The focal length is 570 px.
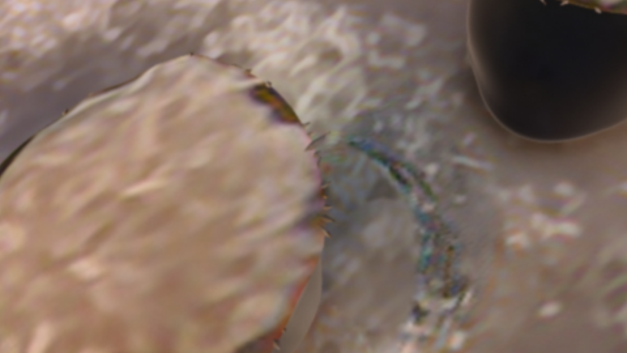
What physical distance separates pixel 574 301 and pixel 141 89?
0.191 meters

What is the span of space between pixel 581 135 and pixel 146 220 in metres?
0.191

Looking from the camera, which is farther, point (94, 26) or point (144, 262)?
point (94, 26)

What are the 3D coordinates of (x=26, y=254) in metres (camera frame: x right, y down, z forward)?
(-0.071, 0.019, 0.142)

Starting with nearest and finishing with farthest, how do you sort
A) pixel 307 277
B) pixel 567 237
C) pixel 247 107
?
pixel 307 277, pixel 247 107, pixel 567 237

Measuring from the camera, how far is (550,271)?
24.5 cm

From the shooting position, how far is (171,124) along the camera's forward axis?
0.157 m

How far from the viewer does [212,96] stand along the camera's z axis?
16.1cm

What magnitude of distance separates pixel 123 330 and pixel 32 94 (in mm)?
194

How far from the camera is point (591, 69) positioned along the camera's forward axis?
0.648 feet

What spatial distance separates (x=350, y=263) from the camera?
25.0 centimetres

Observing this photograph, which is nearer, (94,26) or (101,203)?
(101,203)

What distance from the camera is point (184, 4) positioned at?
302 millimetres

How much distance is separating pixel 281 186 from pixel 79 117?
63 mm

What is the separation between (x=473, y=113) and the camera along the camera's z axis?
0.271m

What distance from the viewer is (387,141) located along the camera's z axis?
0.266 meters

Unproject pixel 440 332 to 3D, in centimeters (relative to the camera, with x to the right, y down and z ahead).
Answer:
(5.3, 6.5, 24.1)

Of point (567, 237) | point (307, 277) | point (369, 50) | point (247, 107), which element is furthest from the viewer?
point (369, 50)

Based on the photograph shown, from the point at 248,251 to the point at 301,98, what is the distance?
0.490 feet

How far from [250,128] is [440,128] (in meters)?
0.136

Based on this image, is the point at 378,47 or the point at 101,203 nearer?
the point at 101,203

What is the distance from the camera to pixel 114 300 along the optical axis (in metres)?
0.134

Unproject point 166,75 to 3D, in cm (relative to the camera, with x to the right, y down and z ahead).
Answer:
(-4.3, -2.9, 16.6)
